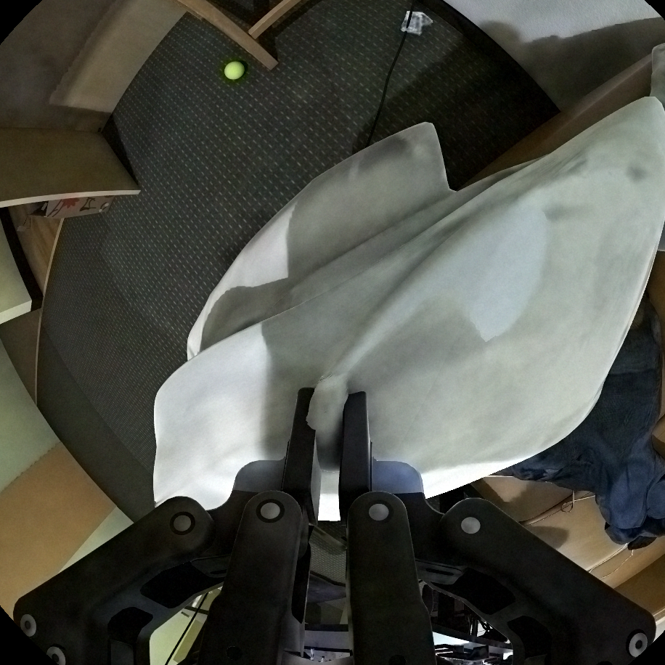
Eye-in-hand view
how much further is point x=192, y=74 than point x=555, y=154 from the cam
68.0 centimetres
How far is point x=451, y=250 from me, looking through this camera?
7.9 centimetres
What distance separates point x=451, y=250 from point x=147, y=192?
126.8 centimetres
